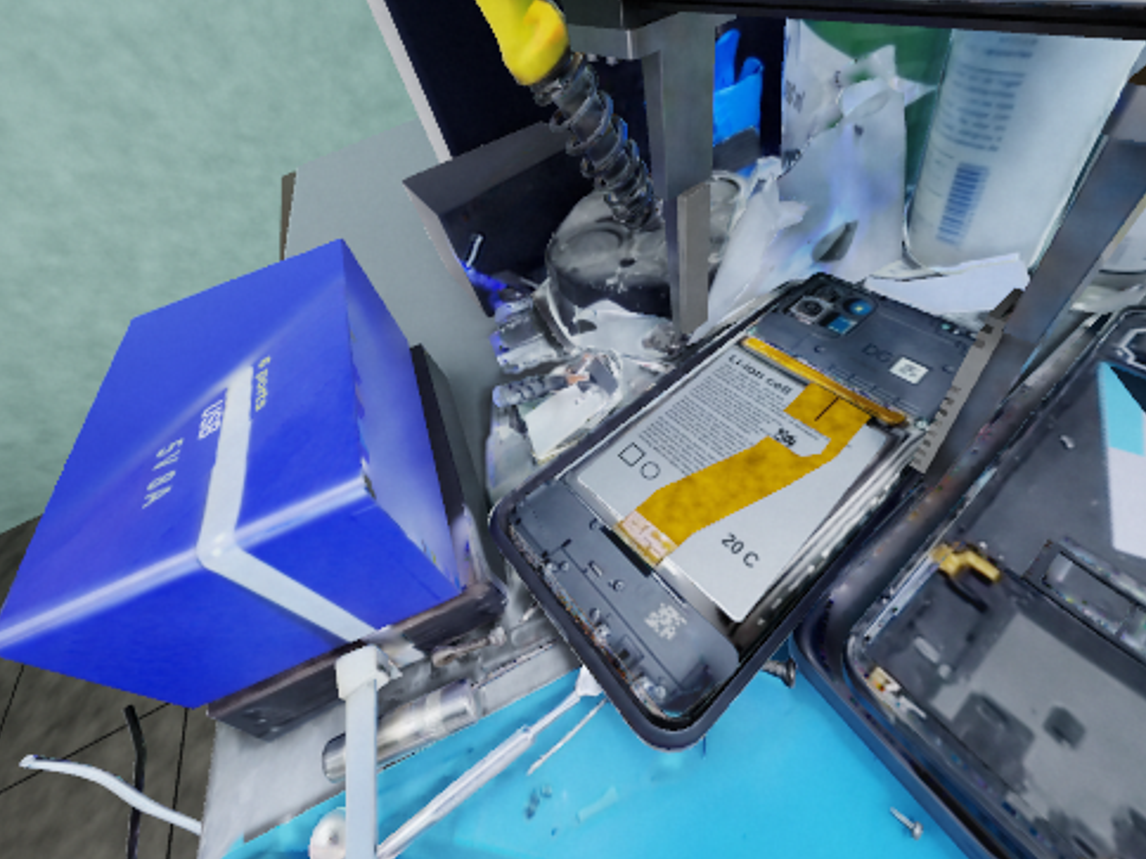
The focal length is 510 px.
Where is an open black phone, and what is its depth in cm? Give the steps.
Location: (865, 375)
Edge pixels: (691, 370), (838, 553)
Span in pixels = √((838 - 691)² + (553 - 370)²) = 235 px
Actual span ≈ 7.7 cm
Depth = focal length × actual span / span in pixels = 510 × 7.7 / 235 = 16.7 cm
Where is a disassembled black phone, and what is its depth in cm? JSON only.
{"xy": [1064, 708], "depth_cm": 10.4}
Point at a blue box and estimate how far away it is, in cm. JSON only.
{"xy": [211, 540], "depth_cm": 10.7}
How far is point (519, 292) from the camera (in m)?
0.281
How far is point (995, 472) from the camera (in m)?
0.140
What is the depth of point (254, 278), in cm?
18.4
